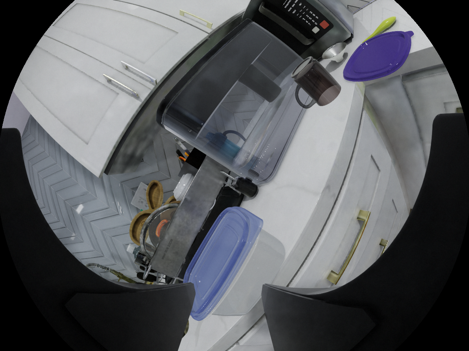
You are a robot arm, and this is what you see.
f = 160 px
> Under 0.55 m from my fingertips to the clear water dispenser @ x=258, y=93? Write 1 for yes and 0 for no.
1
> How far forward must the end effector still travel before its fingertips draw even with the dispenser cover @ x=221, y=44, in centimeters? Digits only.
23.8
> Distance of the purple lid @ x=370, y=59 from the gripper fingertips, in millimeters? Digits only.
431
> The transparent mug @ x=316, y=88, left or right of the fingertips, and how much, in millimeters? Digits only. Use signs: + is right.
+165
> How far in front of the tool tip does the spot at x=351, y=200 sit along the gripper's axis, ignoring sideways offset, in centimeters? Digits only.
14.3
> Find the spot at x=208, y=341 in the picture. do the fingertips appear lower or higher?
higher
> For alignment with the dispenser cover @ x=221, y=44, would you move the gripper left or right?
left
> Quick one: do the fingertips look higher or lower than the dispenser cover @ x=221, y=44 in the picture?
lower
